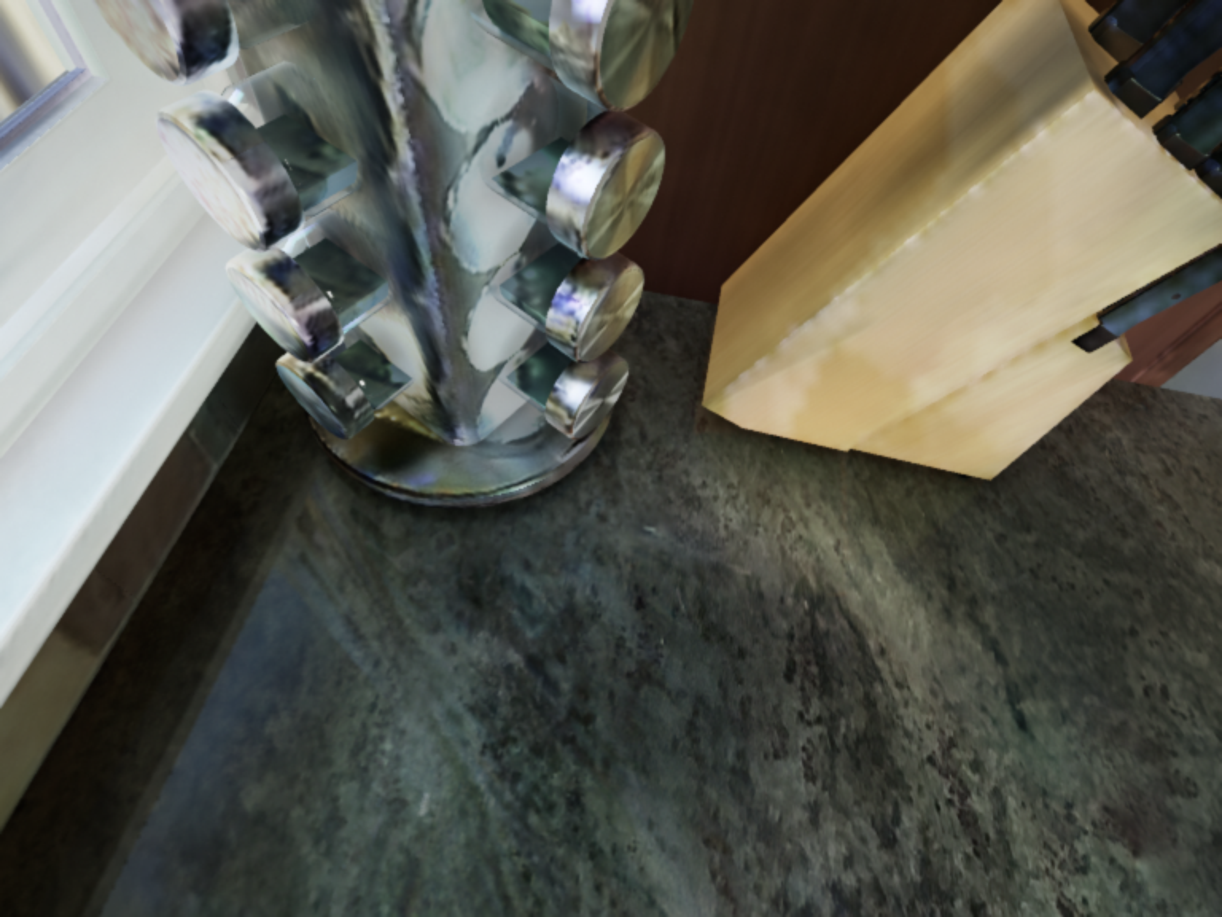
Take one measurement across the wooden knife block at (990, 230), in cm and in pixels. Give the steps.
Real size: about 16.3 cm
Opposite edges: (881, 123), (1126, 365)
Apparent size = sqrt((1126 - 881)^2 + (365 - 123)^2) = 344 px
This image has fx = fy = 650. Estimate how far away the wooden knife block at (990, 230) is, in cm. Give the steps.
Depth = focal length * real size / apparent size = 650 * 16.3 / 344 = 30.8 cm
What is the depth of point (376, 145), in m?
0.21
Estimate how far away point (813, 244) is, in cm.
34.8
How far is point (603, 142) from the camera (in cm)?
20.3
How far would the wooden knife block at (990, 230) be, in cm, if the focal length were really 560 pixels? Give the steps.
Depth = focal length * real size / apparent size = 560 * 16.3 / 344 = 26.5 cm
